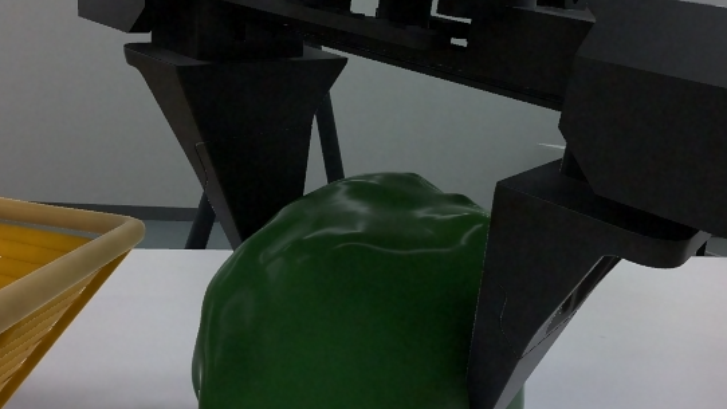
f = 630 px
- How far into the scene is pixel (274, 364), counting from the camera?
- 128 mm
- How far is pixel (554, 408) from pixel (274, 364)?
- 194 mm
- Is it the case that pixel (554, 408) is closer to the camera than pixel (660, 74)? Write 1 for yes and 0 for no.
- 0
